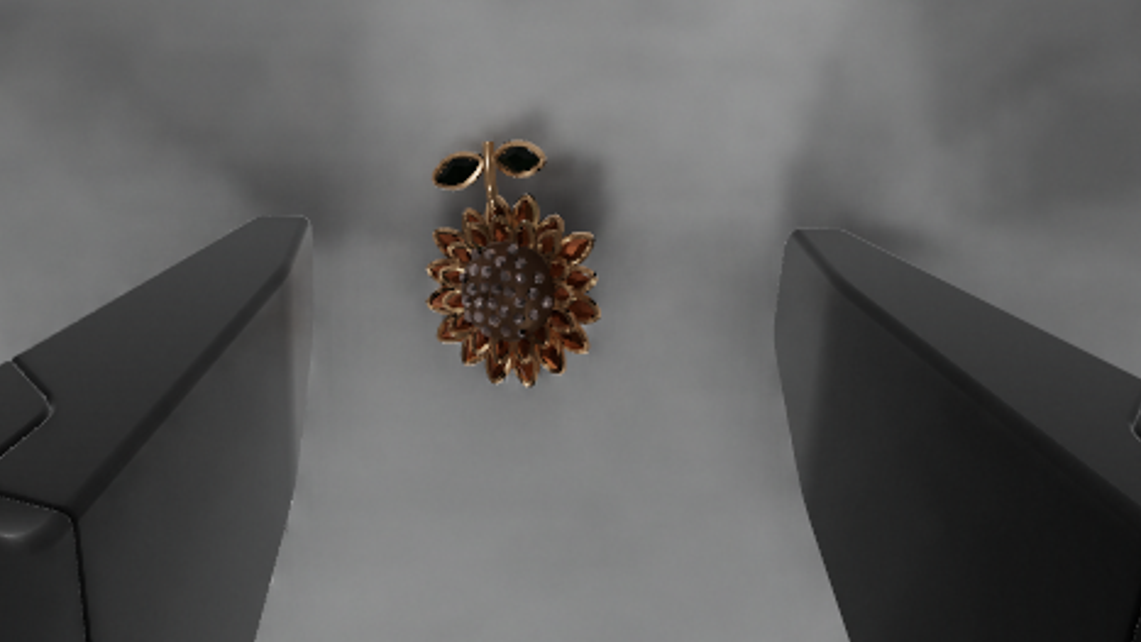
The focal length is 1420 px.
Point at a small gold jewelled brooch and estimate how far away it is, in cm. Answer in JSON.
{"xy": [528, 284], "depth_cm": 11.0}
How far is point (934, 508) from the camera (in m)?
0.08
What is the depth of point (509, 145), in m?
0.11
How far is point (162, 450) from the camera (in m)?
0.07
